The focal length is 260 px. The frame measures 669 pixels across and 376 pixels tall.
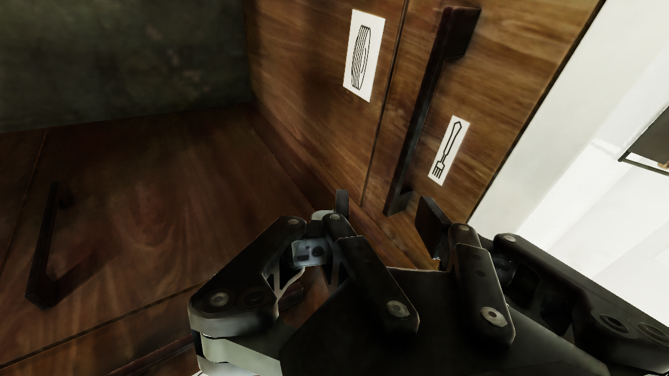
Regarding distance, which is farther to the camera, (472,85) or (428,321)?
(472,85)

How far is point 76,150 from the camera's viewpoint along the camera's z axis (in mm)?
532

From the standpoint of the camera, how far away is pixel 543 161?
0.638ft

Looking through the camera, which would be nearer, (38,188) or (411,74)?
(411,74)

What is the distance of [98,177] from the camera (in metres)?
0.48

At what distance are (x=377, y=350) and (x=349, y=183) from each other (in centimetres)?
38.6

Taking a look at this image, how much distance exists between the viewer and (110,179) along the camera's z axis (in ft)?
1.56

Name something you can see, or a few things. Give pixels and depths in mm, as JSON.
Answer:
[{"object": "black tiered snack rack", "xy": [654, 143], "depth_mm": 272}]

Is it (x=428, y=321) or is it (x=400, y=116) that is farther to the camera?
(x=400, y=116)

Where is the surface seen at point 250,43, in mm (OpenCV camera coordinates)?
(-218, -376, 676)

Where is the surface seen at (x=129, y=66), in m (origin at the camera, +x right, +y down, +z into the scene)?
(-0.541, -0.319, 0.686)

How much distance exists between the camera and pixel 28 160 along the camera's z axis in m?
0.49

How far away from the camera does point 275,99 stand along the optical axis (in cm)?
63.6

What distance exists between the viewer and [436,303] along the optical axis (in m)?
0.08

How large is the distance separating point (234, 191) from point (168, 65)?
0.51 metres

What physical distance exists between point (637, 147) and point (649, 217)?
1.515 feet

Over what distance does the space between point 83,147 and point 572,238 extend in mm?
1182

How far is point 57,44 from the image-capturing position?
0.60m
